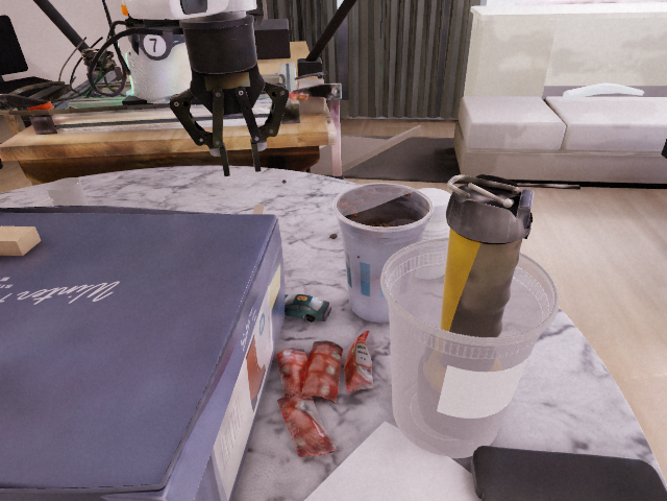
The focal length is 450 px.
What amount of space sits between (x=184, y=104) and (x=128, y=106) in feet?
1.458

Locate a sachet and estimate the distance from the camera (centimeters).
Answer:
[295, 375], 41.6 centimeters

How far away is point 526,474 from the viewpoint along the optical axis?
0.318 m

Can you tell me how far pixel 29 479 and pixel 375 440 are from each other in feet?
0.764

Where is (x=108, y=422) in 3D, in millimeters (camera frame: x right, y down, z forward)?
(-121, 92, 244)

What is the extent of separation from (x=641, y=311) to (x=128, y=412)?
5.920ft

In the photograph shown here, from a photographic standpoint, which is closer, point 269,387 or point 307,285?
point 269,387

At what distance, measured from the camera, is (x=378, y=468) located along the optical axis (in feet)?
1.117

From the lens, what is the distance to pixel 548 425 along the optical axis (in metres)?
0.372

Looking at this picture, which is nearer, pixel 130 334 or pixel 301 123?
pixel 130 334

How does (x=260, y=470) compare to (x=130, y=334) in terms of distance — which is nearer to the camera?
(x=130, y=334)

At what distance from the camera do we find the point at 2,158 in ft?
2.744

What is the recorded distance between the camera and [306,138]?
86.6 centimetres

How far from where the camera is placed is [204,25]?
45.4cm

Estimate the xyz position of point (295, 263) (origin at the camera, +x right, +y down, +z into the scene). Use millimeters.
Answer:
(-49, 17, 581)

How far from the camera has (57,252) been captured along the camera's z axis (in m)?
0.391

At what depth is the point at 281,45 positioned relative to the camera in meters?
1.503

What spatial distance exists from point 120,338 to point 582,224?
7.341ft
